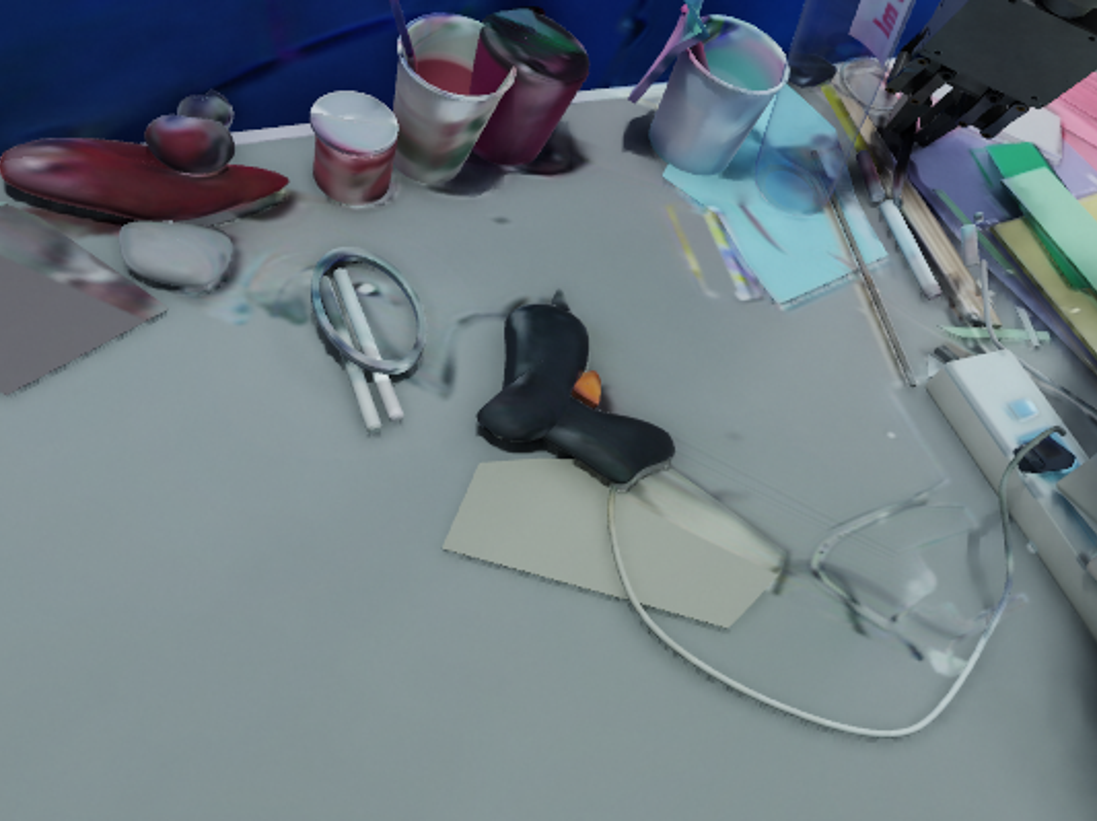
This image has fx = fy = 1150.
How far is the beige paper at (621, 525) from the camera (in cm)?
63.9
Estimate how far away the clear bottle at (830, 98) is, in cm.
74.2
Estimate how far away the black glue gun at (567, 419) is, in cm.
67.1
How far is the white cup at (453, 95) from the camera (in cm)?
69.3
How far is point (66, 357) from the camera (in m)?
0.595
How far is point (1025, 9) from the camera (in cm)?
67.0
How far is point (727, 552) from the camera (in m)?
0.634
